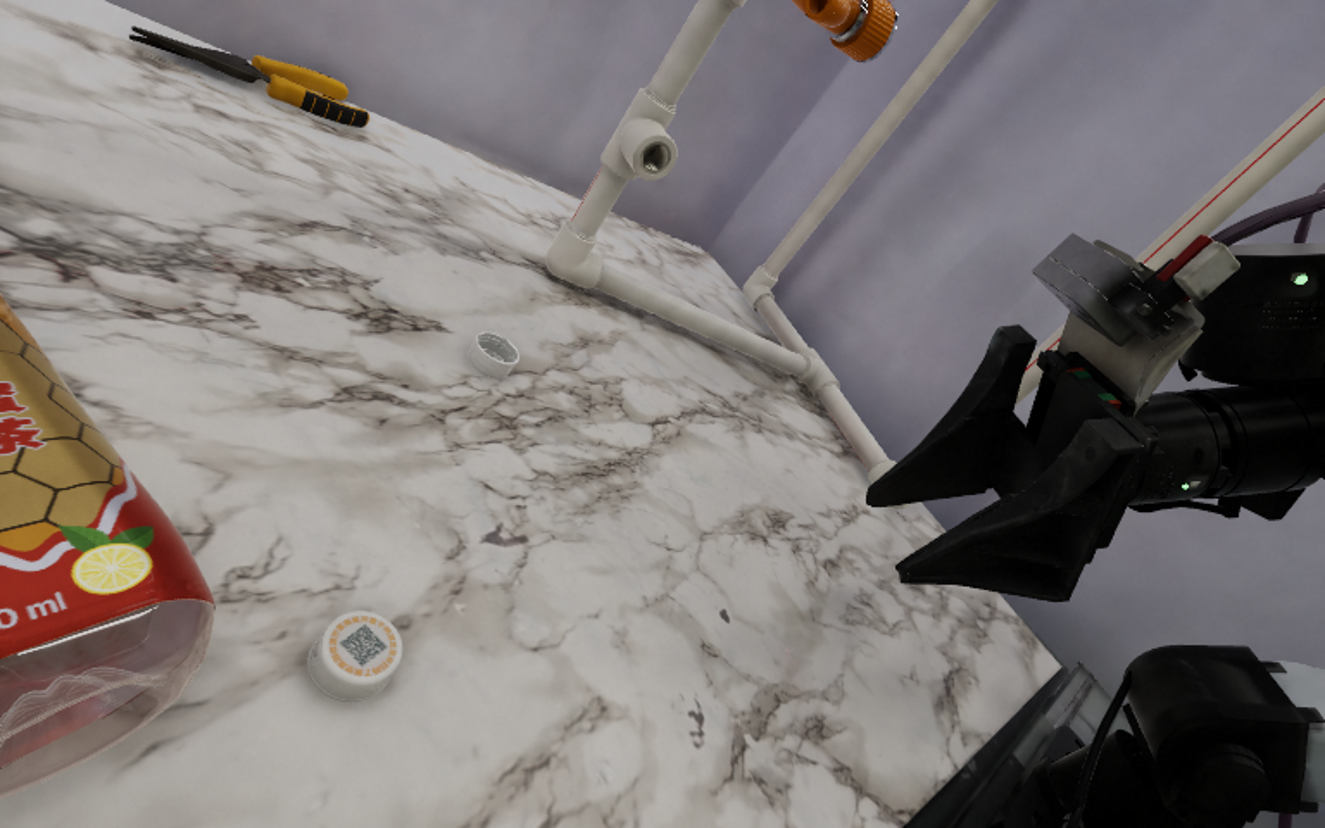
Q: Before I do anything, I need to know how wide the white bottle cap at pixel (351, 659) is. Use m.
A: 0.029 m
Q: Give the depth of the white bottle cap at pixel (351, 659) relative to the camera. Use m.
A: 0.234 m
